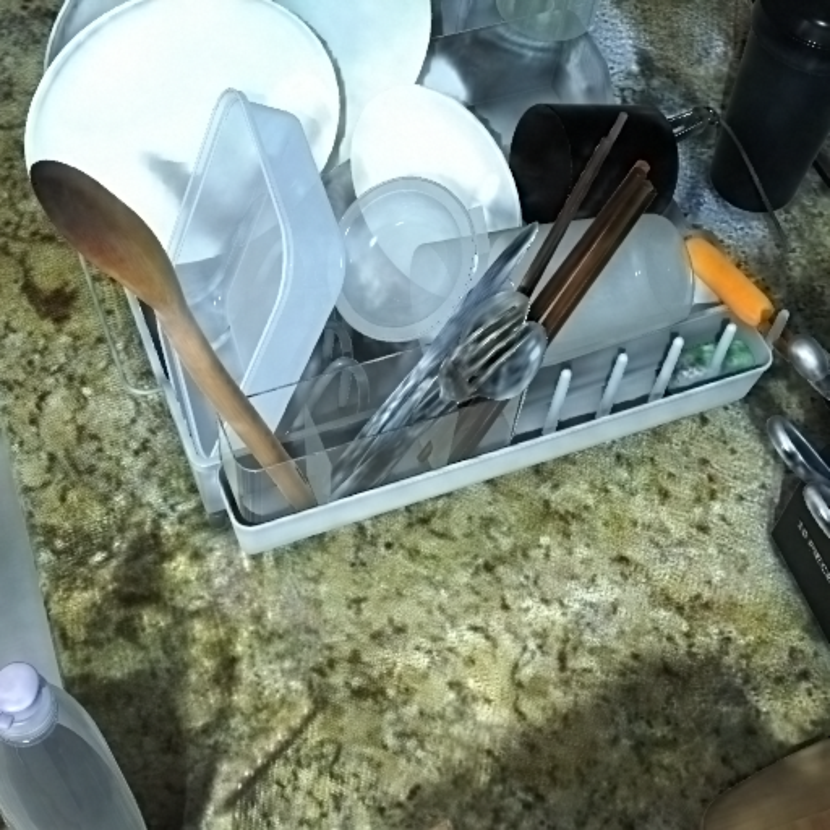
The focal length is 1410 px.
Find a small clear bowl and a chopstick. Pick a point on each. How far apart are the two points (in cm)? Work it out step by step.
Small clear bowl: pixel (383, 294), depth: about 82.7 cm
Chopstick: pixel (608, 234), depth: about 76.0 cm
Gap in the image plane: about 12.6 cm
Depth gap = 82.7 - 76.0 = 6.7 cm
Straight-line distance = sqrt(gap in the image plane^2 + depth gap^2) = sqrt(12.6^2 + 6.7^2) = 14.3 cm
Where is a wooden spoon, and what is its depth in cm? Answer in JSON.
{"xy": [104, 213], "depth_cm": 62.9}
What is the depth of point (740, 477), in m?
0.984
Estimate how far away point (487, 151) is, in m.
0.910
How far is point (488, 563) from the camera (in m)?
0.934
